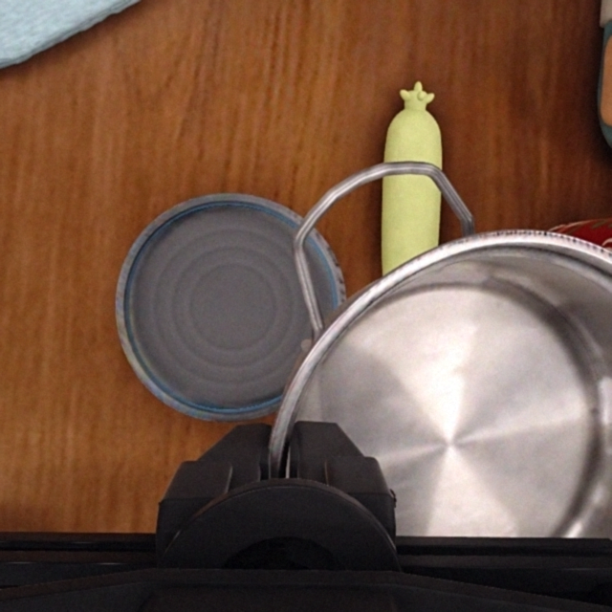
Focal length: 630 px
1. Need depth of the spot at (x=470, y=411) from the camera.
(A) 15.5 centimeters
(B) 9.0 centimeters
A
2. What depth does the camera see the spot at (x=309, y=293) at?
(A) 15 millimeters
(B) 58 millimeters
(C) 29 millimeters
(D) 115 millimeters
D
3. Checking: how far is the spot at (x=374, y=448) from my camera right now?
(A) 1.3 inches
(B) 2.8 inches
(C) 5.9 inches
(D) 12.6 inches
C
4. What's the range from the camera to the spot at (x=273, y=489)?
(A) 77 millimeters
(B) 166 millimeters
A
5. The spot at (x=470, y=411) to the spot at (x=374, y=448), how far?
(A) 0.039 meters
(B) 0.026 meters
B
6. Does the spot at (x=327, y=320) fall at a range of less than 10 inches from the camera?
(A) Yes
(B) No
A
